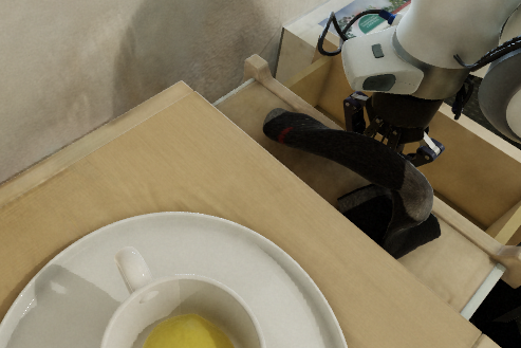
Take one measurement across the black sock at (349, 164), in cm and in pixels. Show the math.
Physical size: about 19.5 cm
Edge pixels: (291, 112), (433, 239)
Size in the image = sqrt((433 - 291)^2 + (239 - 112)^2) = 191 px
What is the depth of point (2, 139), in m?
0.519
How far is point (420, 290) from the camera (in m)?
0.374
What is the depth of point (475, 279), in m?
0.421
